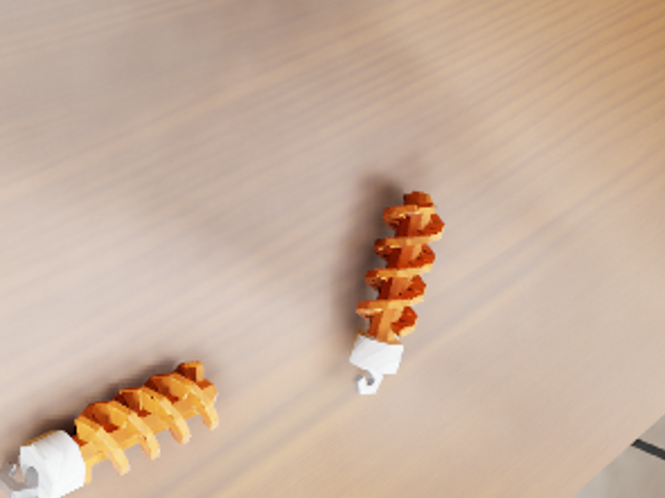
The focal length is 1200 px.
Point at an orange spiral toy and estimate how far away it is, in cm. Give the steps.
Location: (411, 217)
Edge pixels: (364, 394), (421, 191)
Span in the image = √((421 − 364)² + (394 − 191)²) = 211 px
Actual span ≈ 7.9 cm
Distance = focal length × actual span ÷ span in the image = 1200 × 7.9 ÷ 211 = 44.9 cm
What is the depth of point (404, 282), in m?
0.443
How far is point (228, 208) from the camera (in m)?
0.392
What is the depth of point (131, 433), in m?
0.369
